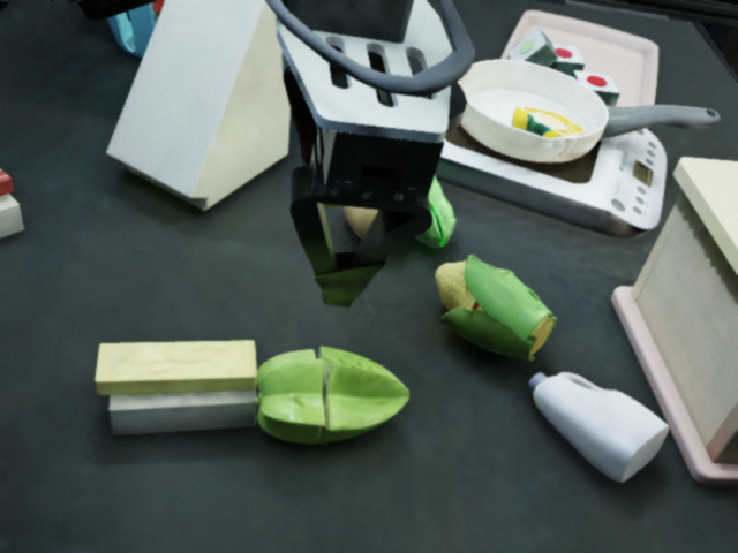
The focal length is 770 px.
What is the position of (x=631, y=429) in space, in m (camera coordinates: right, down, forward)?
(0.133, 0.077, 0.391)

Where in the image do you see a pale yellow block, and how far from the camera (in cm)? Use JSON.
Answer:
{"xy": [128, 369], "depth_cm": 37.1}

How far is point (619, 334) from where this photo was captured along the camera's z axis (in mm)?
490

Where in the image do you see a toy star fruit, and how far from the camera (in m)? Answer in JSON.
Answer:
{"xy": [299, 408], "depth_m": 0.367}

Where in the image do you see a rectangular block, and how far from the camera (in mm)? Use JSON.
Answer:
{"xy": [140, 406], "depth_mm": 370}

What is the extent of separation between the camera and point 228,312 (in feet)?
1.497

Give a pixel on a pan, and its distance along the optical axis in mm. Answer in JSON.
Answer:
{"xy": [488, 125], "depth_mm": 545}

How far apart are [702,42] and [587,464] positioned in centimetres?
66.7

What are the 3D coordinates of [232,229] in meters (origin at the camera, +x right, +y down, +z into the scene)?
(-0.091, -0.031, 0.515)

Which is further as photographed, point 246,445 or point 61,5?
point 61,5

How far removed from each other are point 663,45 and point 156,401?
731mm

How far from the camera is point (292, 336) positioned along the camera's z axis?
0.449 meters

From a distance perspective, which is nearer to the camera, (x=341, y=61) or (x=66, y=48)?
(x=341, y=61)

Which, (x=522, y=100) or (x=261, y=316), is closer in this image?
(x=261, y=316)

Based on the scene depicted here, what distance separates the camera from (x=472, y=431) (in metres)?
0.415

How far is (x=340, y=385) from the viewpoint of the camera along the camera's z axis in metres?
0.379

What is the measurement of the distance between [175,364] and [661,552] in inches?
9.99

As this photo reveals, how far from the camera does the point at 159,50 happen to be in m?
0.504

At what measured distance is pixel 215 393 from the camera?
382 millimetres

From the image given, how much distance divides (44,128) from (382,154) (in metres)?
0.413

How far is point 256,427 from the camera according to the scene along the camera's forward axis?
0.397 metres
